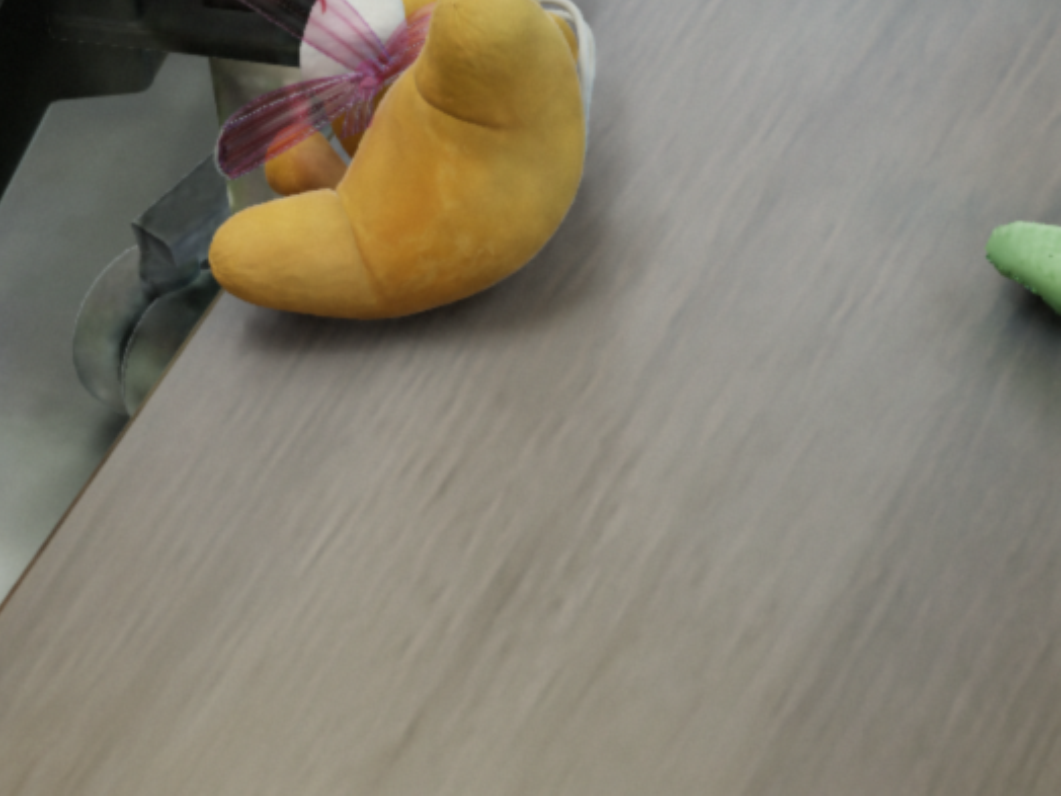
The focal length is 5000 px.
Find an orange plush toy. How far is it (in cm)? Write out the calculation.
Location: (482, 124)
Edge pixels: (249, 102), (592, 90)
Span in the image = sqrt((592 - 249)**2 + (102 - 90)**2) = 343 px
Physical span ~ 5.1 cm
Depth = focal length * physical span / span in the image = 5000 * 5.1 / 343 = 74.3 cm
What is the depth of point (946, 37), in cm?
75.5
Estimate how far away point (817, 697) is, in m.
0.644
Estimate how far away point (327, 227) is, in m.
0.700
